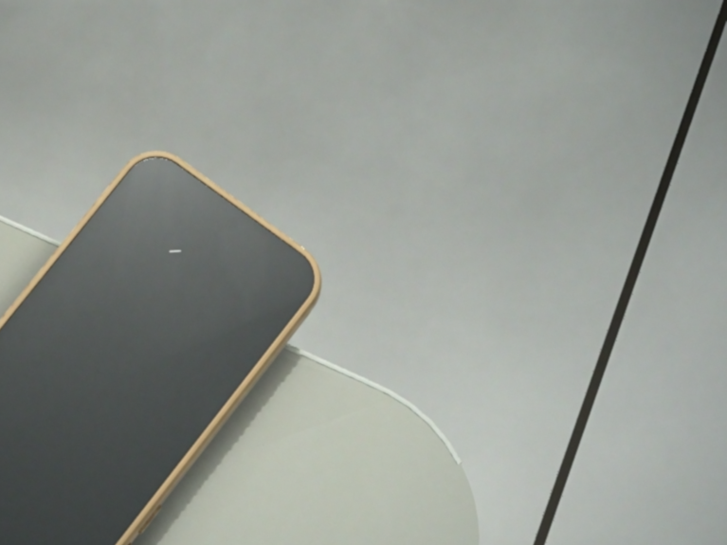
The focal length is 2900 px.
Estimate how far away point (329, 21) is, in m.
1.748
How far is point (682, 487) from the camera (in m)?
1.672
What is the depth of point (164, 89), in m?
1.734
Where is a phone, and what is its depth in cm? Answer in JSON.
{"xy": [182, 345], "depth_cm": 90.1}
